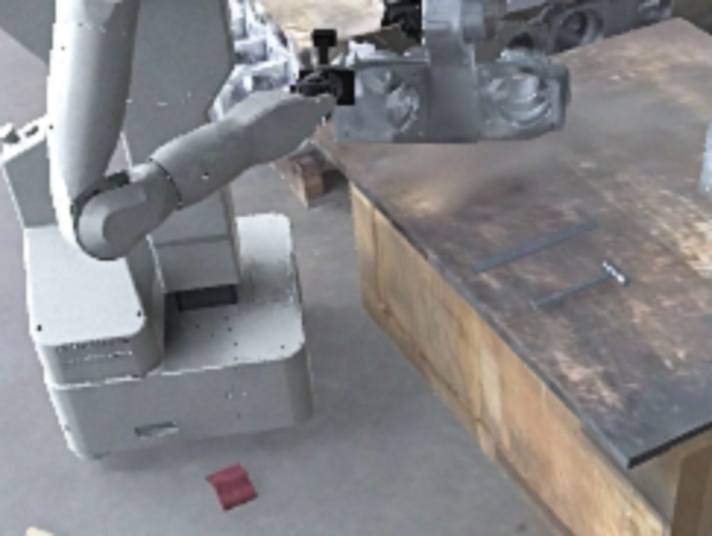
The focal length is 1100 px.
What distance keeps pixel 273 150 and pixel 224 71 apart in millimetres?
182

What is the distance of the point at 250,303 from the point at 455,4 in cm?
72.8

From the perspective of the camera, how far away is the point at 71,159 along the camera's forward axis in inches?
65.23

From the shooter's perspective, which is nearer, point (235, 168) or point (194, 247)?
point (235, 168)

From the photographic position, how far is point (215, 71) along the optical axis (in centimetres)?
192.8

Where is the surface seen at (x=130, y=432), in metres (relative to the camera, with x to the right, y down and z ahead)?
(-0.444, 0.325, 2.193)

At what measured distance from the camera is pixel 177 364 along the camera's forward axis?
2.134 meters

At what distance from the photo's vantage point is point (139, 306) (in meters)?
2.076

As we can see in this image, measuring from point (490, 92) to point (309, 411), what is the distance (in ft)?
2.411

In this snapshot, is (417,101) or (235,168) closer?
(235,168)

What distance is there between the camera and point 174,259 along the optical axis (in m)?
2.163

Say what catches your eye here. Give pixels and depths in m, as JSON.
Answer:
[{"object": "silver metal casting", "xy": [455, 92], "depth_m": 2.130}]

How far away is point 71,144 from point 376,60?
686 millimetres

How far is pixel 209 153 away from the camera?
178.4 cm

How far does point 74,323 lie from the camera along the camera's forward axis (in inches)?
81.34

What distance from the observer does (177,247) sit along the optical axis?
2147 mm

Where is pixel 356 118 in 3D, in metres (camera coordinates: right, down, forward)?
(0.002, -0.298, 2.225)

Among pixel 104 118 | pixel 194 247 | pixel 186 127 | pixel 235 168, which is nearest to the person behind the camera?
pixel 104 118
